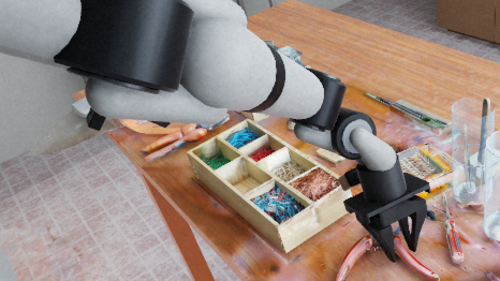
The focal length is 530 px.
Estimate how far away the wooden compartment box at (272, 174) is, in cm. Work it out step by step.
Actual span ≈ 14.8 cm
Opposite edges: (239, 214), (296, 148)
Span in pixels = sqrt((296 - 239)^2 + (214 - 148)^2) = 87 px
Distance = focal length * actual span / span in pixels = 530 * 14.8 / 87 = 90.2 cm
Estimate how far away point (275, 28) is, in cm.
149.6
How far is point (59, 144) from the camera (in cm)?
127.0
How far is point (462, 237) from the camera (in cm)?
76.5
